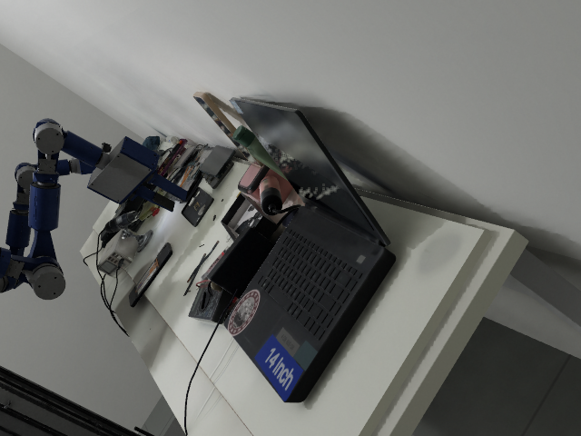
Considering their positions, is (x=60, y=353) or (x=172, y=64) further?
(x=60, y=353)

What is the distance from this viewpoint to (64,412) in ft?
6.464

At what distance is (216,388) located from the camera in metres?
1.269

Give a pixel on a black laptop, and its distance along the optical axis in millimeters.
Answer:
[295, 348], 1072 millimeters

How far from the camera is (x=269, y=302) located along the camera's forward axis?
121.9 cm

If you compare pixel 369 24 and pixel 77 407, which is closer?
pixel 369 24

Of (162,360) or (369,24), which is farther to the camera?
(162,360)

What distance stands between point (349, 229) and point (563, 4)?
2.310 ft

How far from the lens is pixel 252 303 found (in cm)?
126.5

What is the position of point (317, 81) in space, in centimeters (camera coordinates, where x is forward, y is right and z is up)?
(89.7, 3.0, 15.2)

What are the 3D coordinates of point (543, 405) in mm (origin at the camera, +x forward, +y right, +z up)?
(1765, 557, -413)

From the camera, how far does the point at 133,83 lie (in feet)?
6.128

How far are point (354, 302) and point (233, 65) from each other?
35.2 centimetres

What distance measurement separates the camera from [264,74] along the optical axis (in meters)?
1.014

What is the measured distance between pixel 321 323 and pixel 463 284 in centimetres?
21.4

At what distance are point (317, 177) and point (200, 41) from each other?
23.9 centimetres

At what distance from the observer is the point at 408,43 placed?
62.9 cm

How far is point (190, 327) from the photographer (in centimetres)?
150.8
